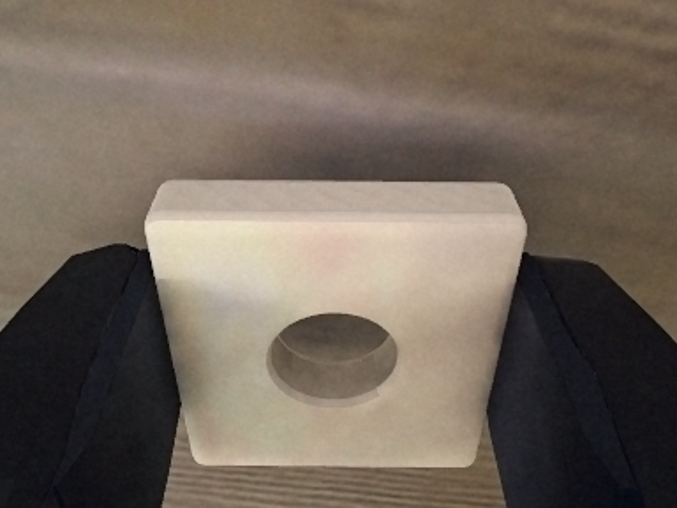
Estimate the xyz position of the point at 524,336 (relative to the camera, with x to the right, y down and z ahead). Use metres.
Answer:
(0.021, 0.009, 0.071)

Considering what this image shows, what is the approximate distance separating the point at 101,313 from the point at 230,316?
0.01 metres

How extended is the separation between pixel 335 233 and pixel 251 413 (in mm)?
32

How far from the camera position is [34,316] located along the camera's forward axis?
6.6 centimetres

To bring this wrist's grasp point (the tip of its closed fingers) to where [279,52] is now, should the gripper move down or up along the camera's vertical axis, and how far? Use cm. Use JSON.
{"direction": "up", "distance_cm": 3.6}

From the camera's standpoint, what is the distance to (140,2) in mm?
83

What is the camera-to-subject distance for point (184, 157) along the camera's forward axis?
0.316 feet

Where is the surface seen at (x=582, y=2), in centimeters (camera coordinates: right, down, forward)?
(3.2, -3.3, 8.4)

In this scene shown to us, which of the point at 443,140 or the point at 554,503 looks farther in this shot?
the point at 443,140

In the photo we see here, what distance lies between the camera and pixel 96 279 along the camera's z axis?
71 mm

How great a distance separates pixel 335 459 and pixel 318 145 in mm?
47

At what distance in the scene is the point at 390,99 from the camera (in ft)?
0.30

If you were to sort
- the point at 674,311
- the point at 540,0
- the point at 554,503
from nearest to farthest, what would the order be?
the point at 554,503 < the point at 540,0 < the point at 674,311

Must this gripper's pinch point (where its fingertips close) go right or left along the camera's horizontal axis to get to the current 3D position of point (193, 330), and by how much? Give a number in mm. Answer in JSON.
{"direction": "left", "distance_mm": 17}

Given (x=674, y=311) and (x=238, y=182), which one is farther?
(x=674, y=311)

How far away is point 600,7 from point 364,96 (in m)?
0.03

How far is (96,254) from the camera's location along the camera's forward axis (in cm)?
7.6

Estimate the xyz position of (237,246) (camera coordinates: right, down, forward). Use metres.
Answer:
(-0.011, -0.001, 0.070)

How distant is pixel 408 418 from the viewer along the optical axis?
0.288ft

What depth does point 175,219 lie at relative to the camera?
6.8 cm

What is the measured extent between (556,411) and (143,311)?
0.145 feet

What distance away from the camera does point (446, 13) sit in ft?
0.28

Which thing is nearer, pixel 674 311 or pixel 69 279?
pixel 69 279

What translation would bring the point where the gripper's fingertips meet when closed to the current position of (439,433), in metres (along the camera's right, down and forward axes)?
(0.015, 0.018, 0.001)

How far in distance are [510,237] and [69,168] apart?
6.8 cm

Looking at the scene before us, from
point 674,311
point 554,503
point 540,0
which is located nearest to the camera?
point 554,503

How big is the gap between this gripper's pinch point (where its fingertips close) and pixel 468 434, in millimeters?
26
